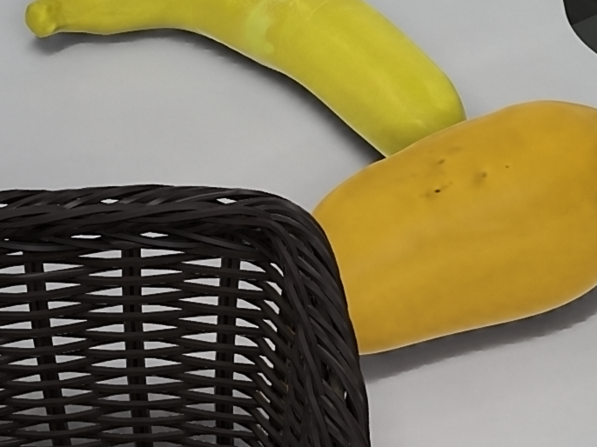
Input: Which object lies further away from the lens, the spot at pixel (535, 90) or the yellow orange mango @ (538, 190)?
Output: the spot at pixel (535, 90)
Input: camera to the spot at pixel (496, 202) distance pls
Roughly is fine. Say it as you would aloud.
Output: seventy-seven centimetres
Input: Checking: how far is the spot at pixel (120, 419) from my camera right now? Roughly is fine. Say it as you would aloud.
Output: seventy-two centimetres
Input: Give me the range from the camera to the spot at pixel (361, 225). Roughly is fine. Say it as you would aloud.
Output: seventy-seven centimetres
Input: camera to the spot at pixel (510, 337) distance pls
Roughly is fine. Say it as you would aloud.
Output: seventy-nine centimetres
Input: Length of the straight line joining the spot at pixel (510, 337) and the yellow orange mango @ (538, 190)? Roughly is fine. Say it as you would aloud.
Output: five centimetres
